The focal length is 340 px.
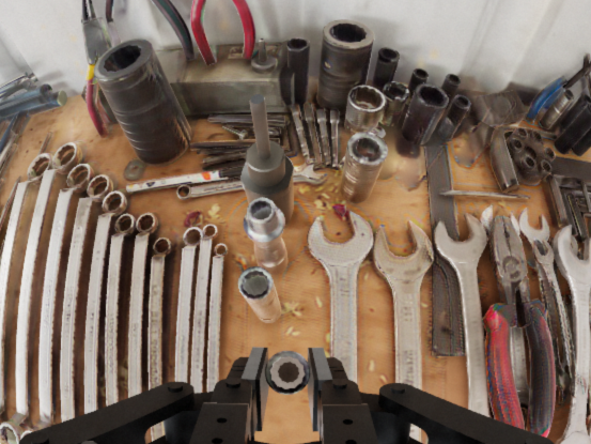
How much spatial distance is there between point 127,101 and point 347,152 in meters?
0.173

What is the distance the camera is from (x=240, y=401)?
90mm

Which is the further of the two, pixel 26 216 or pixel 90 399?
pixel 26 216

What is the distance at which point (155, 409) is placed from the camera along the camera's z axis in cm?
8.1

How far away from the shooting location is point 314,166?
308mm

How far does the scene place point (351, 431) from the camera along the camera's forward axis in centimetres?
6.7

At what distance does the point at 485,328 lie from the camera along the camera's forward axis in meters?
0.235

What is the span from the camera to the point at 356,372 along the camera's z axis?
9.03 inches

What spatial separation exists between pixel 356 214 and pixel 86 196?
261mm

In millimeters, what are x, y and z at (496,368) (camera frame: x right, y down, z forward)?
(153, 111, 213)

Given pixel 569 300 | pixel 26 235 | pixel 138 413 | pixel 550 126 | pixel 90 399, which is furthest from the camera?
pixel 550 126

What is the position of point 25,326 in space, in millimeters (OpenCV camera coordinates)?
(-244, 93, 231)

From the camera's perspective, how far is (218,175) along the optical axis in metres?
0.295

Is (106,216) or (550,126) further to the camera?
(550,126)

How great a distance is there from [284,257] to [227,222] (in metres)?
0.068

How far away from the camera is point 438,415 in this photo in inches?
3.05

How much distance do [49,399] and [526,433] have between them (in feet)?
1.061
